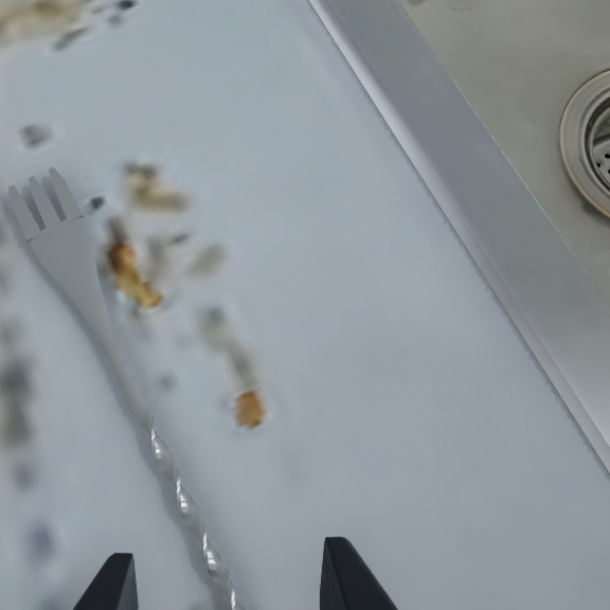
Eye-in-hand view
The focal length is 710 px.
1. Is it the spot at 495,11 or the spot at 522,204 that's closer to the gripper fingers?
the spot at 522,204
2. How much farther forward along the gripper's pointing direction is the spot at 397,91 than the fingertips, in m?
0.130 m
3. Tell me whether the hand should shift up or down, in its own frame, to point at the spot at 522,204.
up
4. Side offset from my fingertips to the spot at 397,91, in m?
right by 0.047 m
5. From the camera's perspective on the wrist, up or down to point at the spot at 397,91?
up
